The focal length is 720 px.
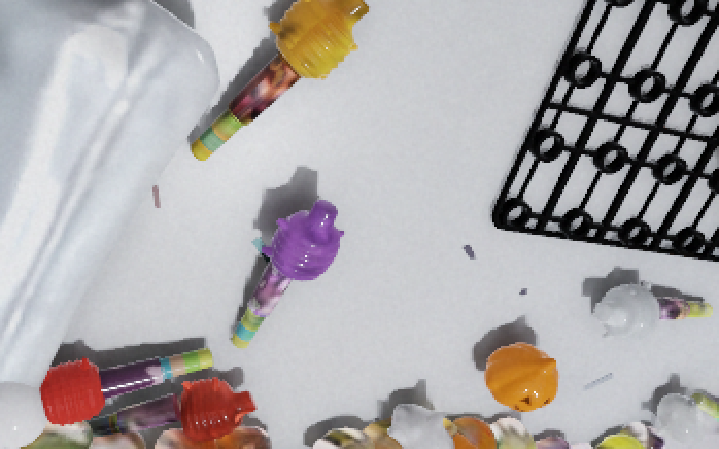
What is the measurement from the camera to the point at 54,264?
269 millimetres

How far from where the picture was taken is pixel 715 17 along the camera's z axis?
33.6cm

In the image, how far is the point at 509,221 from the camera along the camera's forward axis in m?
0.358

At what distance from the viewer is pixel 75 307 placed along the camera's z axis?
0.925 ft

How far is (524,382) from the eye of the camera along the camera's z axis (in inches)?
14.72

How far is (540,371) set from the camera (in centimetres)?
37.5

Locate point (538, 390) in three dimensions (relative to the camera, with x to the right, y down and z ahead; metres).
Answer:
(0.085, 0.081, 0.375)

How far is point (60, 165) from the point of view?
25.0 centimetres

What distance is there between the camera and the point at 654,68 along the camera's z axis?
0.339 meters

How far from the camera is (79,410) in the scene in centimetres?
29.6

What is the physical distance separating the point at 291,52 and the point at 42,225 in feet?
0.375

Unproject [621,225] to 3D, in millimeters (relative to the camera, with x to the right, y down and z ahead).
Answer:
(128, 0, 385)

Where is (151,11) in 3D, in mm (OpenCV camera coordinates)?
(-69, -70, 225)
